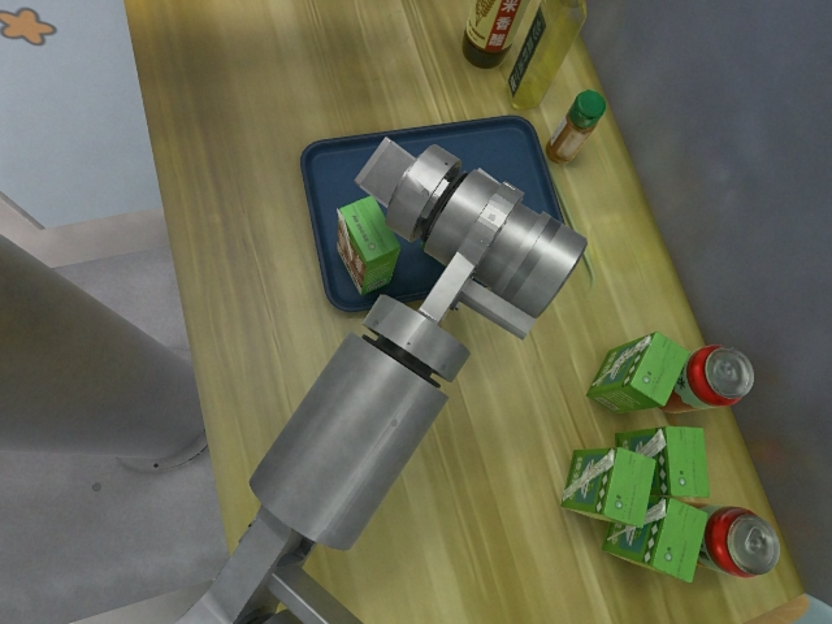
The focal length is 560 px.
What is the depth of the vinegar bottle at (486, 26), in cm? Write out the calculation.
True size ≈ 6.1 cm
Opposite edges: (468, 19), (514, 38)
Size in the image = √((514 − 468)² + (38 − 19)²) = 50 px
Distance from the camera = focal length × true size / size in the image = 560 × 6.1 / 50 = 68.3 cm
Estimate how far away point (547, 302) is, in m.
0.28
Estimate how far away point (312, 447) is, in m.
0.26
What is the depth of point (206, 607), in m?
0.26
